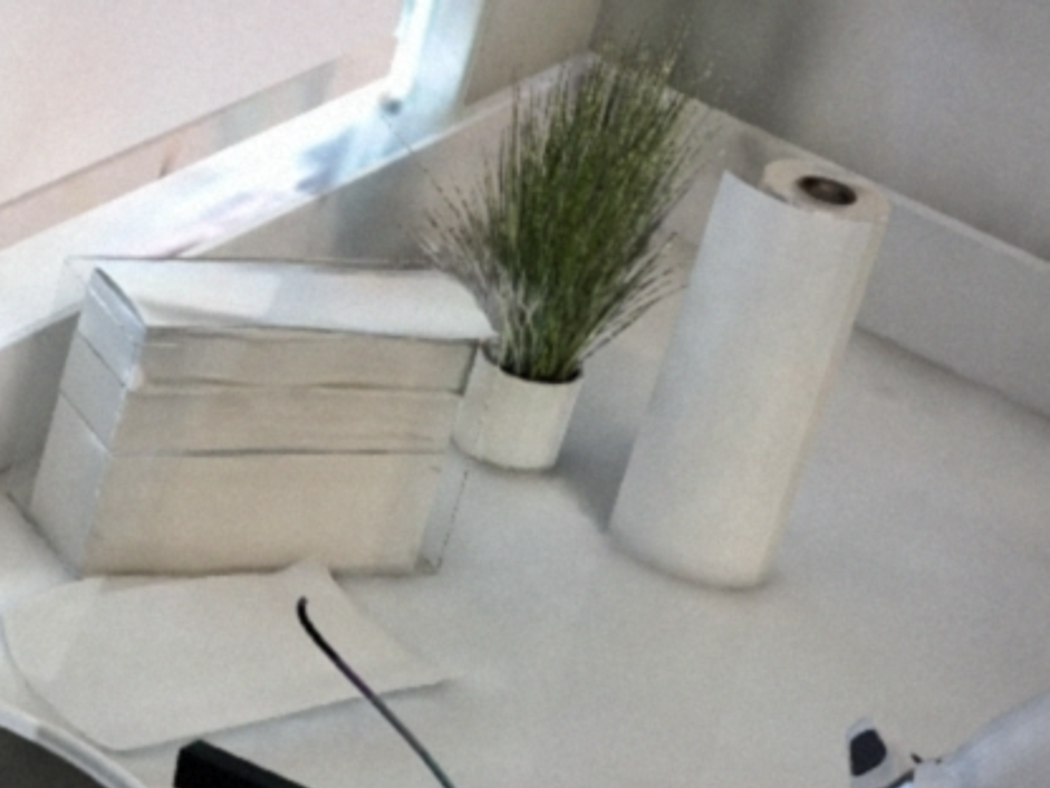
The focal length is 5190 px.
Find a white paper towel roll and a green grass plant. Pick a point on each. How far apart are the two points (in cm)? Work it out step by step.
White paper towel roll: pixel (675, 503), depth ≈ 348.4 cm
Green grass plant: pixel (589, 248), depth ≈ 350.0 cm
Gap in the image plane ≈ 18.1 cm
Depth gap = 350.0 - 348.4 = 1.6 cm
Straight-line distance = √(gap in the image plane² + depth gap²) = √(18.1² + 1.6²) = 18.2 cm
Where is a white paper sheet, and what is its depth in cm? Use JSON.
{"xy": [230, 652], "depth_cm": 325.3}
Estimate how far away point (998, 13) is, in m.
3.839
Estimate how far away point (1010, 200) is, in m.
3.876
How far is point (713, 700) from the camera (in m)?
3.358
